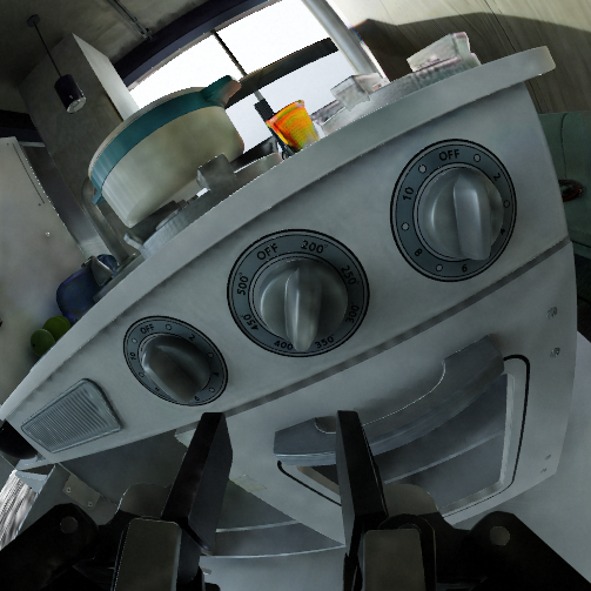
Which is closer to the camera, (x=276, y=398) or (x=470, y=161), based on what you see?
(x=470, y=161)

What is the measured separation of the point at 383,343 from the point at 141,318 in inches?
4.55

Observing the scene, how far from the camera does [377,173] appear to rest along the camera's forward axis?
0.329ft

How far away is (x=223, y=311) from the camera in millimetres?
128

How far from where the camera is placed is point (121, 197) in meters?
0.176

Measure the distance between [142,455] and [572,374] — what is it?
1.646 feet

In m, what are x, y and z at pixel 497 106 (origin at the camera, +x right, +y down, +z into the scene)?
(0.079, -0.074, 0.083)

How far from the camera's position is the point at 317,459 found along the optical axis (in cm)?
13.3

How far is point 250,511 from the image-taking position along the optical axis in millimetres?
279

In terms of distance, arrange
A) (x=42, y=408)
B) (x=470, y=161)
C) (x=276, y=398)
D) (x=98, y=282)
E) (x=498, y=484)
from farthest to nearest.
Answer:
(x=98, y=282)
(x=498, y=484)
(x=42, y=408)
(x=276, y=398)
(x=470, y=161)

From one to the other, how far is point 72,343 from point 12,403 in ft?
0.520

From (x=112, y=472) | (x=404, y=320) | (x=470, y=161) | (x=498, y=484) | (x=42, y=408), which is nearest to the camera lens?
(x=470, y=161)

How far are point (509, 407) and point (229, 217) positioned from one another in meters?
0.201

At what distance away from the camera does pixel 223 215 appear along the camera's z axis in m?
0.105

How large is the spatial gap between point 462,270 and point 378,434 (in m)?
0.079

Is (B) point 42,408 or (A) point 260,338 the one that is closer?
(A) point 260,338

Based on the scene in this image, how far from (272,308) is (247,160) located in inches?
5.74

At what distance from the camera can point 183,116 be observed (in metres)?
0.163

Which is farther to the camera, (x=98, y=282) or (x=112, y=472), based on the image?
(x=98, y=282)

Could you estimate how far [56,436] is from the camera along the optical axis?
19.5cm

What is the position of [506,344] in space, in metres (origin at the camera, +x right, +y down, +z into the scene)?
(0.110, 0.026, 0.129)

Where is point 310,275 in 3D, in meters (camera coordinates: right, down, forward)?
(0.005, -0.007, 0.108)

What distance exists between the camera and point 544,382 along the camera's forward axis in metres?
0.142
